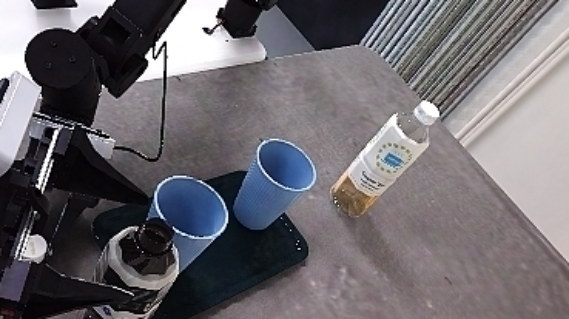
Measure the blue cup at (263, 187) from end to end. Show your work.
Real span ≈ 12.3 cm
Edges: (235, 215), (302, 149)
Span in pixels = √((302 - 235)² + (215 - 149)²) = 94 px
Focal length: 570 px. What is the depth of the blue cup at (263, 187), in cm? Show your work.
Distance from the camera = focal length · real span / span in pixels = 570 · 12.3 / 94 = 74.6 cm
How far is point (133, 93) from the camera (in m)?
0.82
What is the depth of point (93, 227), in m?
0.65
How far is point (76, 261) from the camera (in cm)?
63.1
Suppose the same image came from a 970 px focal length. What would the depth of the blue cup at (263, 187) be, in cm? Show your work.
Distance from the camera = focal length · real span / span in pixels = 970 · 12.3 / 94 = 126.9 cm
